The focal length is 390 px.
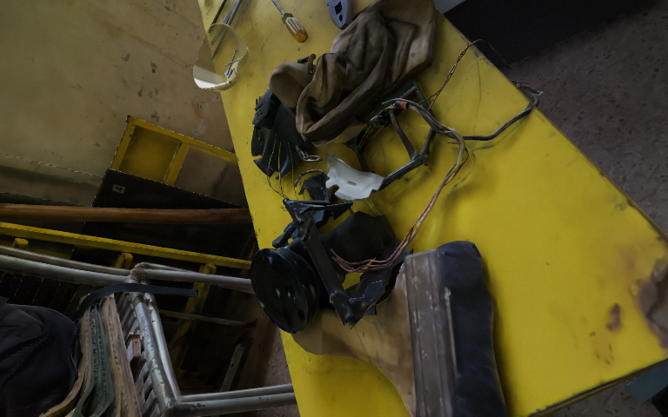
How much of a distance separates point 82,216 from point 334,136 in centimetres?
90.2

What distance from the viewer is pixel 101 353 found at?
732mm

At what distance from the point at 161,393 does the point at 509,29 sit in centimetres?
87.8

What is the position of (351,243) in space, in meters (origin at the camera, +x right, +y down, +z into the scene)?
(0.016, 0.031, 0.345)

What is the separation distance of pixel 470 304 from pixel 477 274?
21 millimetres

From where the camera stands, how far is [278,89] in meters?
0.422

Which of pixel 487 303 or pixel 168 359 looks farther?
pixel 168 359

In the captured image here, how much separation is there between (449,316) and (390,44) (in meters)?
0.251

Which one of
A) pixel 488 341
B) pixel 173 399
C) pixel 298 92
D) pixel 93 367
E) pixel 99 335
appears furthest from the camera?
pixel 99 335

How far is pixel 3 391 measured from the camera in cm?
66.0

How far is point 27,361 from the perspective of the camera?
67.6cm

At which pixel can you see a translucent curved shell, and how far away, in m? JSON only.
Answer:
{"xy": [210, 56], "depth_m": 0.672}

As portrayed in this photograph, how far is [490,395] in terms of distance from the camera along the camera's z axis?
0.251 metres

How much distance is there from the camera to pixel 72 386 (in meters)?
0.692

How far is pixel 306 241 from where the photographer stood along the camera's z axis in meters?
0.304

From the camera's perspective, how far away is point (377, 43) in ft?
1.255

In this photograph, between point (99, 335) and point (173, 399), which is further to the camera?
point (99, 335)

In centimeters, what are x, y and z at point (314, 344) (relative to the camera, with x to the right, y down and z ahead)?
(-1.8, 12.5, 36.2)
